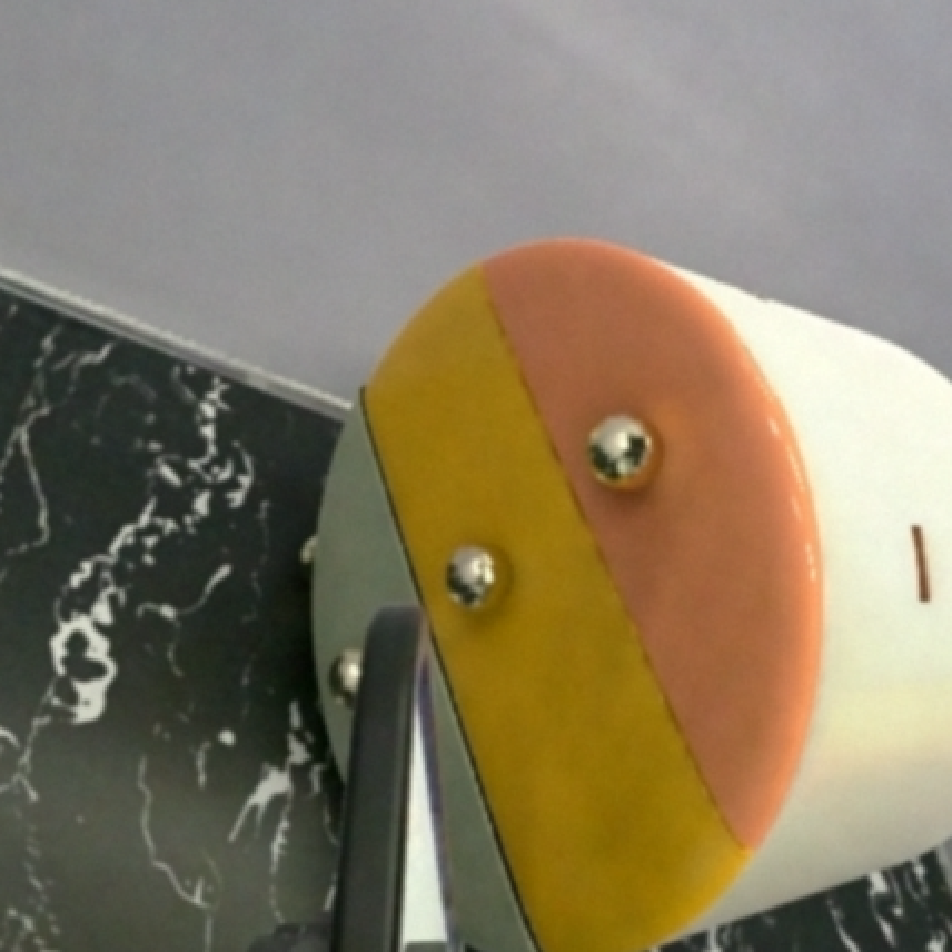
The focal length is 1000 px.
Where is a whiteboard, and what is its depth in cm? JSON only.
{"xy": [394, 750], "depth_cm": 9.3}
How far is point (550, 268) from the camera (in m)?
0.35
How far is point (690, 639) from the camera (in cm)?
28.2
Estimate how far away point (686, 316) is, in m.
0.30
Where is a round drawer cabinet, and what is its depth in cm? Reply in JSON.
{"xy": [730, 512], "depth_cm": 27.9}
